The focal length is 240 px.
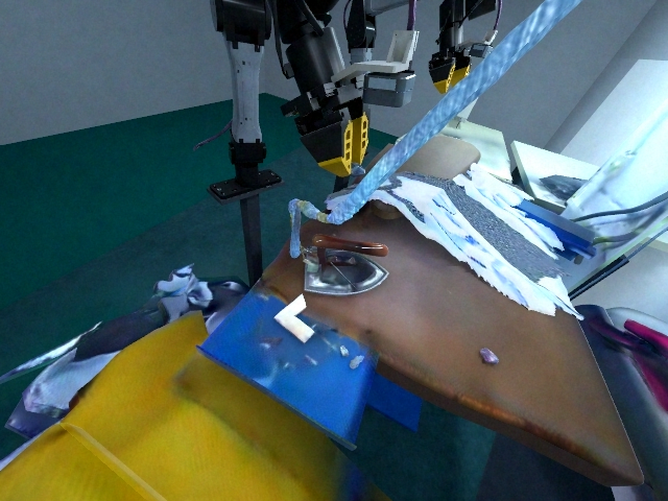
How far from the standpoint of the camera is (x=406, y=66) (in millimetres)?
235

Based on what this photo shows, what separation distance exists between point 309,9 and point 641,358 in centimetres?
99.3

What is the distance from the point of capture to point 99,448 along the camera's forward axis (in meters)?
0.273

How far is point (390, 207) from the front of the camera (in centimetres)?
62.2

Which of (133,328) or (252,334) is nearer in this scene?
(252,334)

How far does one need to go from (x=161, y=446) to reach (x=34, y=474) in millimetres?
107

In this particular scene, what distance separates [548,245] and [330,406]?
2.793 ft

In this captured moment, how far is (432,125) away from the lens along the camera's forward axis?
23.5 centimetres

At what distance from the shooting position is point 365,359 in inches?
16.90

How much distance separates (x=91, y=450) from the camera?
0.261 metres

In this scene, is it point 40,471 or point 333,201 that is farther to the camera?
point 333,201

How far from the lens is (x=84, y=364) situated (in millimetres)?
582

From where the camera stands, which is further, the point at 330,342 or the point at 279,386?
the point at 330,342

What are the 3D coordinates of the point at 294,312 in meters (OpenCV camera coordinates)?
(-0.075, 0.119, 0.462)

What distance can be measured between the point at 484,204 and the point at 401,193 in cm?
35.4

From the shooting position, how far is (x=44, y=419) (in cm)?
54.2

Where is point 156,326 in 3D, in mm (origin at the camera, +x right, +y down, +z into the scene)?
(-506, 215, 688)

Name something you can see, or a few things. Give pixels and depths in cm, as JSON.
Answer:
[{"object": "white block", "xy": [304, 334], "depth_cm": 43.6}, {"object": "blue tray", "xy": [255, 337], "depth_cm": 42.3}, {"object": "iron", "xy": [343, 272], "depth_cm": 51.8}]
